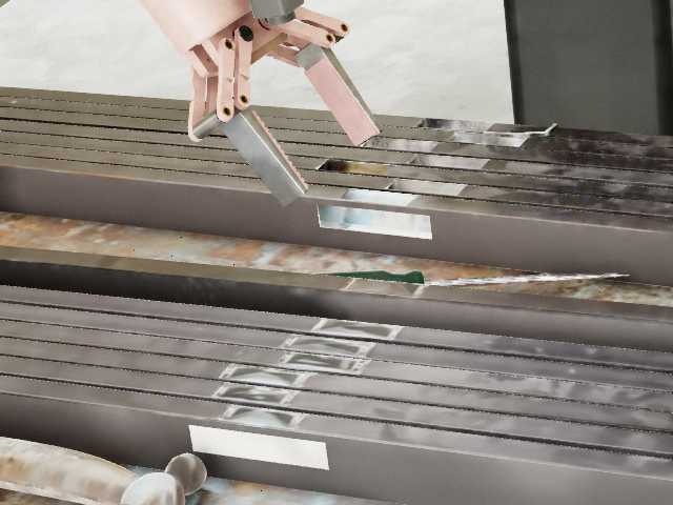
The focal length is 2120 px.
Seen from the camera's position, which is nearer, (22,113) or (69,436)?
(69,436)

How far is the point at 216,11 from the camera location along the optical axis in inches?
48.94

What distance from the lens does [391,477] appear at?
3.608 feet

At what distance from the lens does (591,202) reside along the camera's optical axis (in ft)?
4.350

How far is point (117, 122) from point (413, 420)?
0.516 metres

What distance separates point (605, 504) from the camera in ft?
3.448

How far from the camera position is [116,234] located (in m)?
1.460

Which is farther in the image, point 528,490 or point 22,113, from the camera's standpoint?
point 22,113

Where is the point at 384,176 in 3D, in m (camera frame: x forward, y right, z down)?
(1.402, 0.032, -0.050)

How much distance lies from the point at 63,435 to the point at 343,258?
0.891ft

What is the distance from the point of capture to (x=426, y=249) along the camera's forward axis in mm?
1358

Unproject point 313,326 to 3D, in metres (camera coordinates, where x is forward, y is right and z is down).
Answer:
(1.218, -0.013, 0.043)

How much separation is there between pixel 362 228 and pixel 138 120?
0.783ft

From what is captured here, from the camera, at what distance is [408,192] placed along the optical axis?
4.508ft

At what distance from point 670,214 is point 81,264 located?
366 millimetres

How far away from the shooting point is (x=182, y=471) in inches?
44.11

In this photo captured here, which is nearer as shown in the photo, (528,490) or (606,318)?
(528,490)
